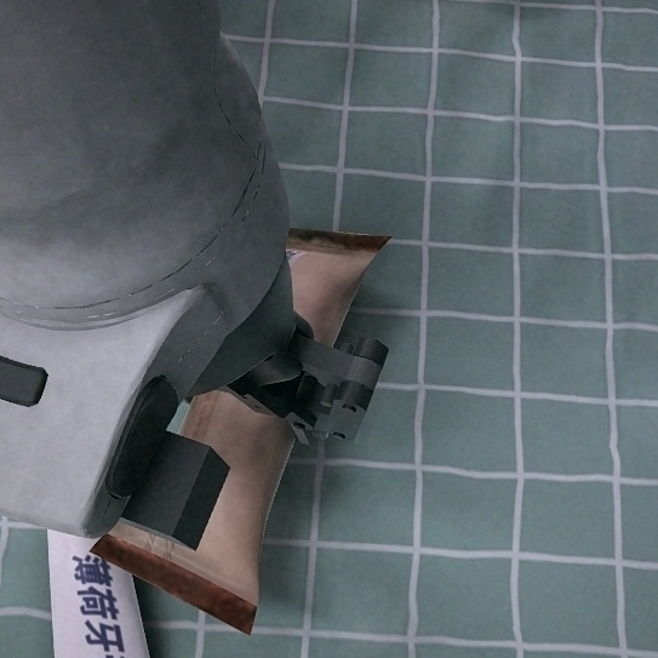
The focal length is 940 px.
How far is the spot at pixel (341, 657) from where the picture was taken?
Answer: 426 millimeters
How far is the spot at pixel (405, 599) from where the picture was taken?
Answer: 433 millimeters
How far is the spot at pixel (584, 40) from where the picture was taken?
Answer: 534 millimeters
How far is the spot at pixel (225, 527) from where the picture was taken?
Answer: 390 millimeters
